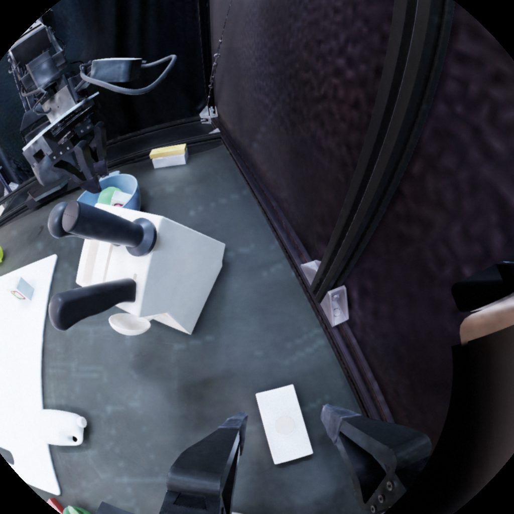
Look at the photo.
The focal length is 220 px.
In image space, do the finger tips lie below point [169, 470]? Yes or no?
No.
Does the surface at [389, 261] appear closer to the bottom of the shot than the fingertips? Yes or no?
No.
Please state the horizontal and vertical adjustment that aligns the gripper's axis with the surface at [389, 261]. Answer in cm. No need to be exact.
It's 7 centimeters right and 10 centimeters up.
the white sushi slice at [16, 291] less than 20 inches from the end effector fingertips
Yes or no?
Yes
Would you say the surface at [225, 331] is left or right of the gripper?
Left, judging by the image.
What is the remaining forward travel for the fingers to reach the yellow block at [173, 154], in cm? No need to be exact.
28 centimeters along the approach axis.
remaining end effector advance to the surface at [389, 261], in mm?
The surface at [389, 261] is 18 millimeters ahead.
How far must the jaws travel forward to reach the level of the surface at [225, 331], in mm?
97 millimeters in the pointing direction.
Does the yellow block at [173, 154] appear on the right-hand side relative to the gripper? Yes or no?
No
